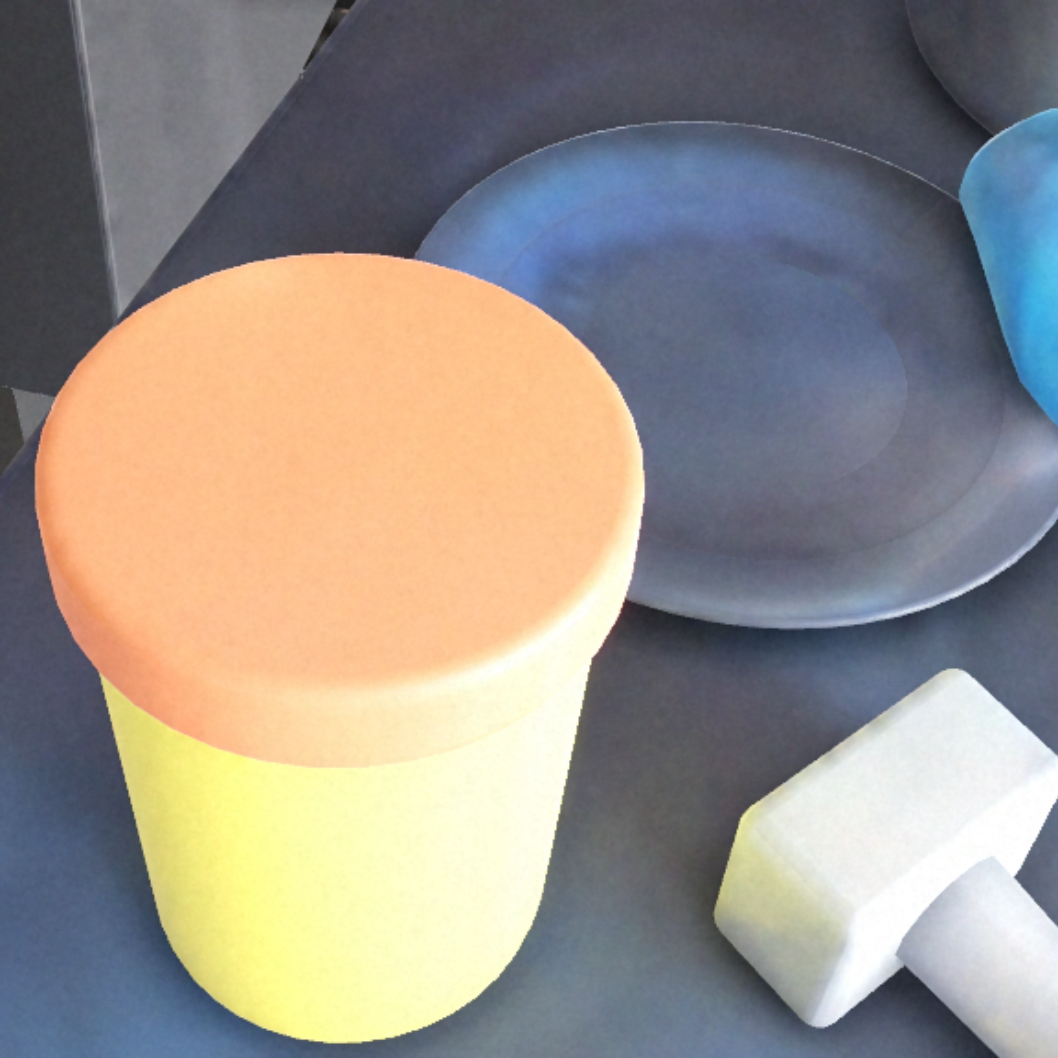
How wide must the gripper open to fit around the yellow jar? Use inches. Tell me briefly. Best guess: 3 inches.
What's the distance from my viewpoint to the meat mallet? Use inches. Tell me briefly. It's about 11 inches away.
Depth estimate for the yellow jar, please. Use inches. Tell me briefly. The depth is 9 inches.
